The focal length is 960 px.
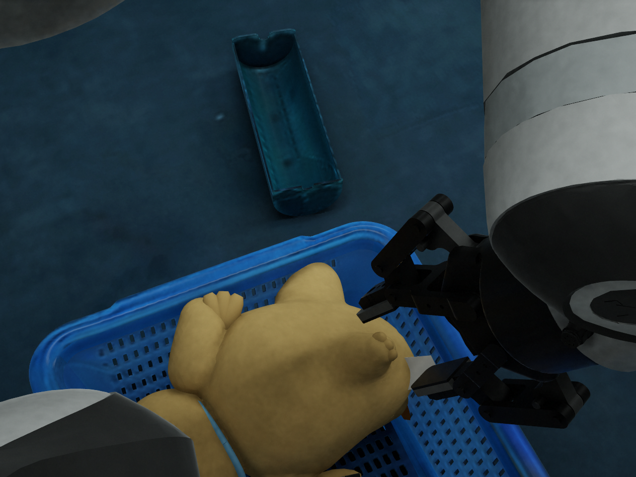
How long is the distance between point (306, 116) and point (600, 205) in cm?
58.8

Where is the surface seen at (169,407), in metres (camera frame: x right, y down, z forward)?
(-0.091, 0.103, 0.585)

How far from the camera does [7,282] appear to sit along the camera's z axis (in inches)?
29.60

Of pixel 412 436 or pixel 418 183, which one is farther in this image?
pixel 418 183

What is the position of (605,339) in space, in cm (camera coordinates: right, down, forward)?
(11.8, 4.2, 39.5)

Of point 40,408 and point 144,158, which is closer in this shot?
point 40,408

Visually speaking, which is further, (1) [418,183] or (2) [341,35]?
(2) [341,35]

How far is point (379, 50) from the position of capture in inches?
35.60

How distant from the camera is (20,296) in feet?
2.447

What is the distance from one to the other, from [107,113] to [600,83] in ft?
2.092

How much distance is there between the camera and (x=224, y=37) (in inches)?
35.62

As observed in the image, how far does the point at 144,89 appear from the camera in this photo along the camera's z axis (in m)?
0.866

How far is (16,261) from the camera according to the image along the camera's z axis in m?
0.763

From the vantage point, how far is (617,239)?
269mm

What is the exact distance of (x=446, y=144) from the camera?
2.776ft

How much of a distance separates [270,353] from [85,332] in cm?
12.2

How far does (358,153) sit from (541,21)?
0.545 m
